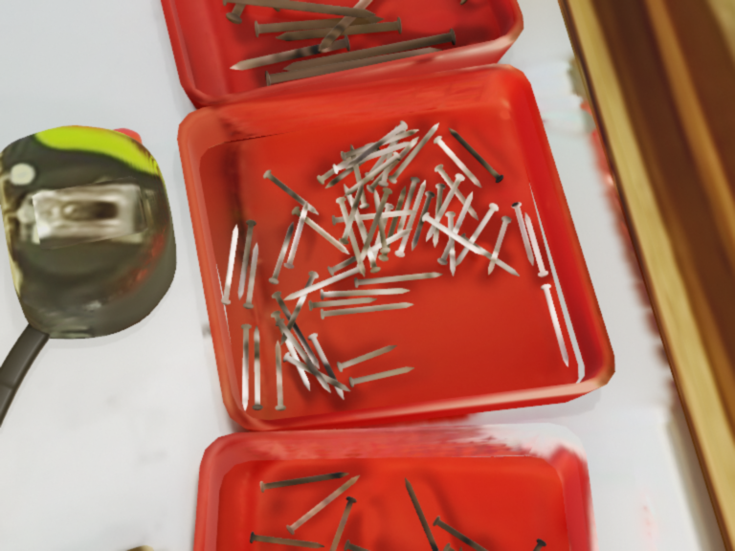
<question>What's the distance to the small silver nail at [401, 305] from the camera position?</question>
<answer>18.0 inches</answer>
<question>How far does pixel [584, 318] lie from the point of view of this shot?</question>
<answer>17.8 inches</answer>
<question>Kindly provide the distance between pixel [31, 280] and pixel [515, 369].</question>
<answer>5.9 inches</answer>
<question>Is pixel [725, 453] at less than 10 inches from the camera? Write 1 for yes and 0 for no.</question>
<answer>0</answer>
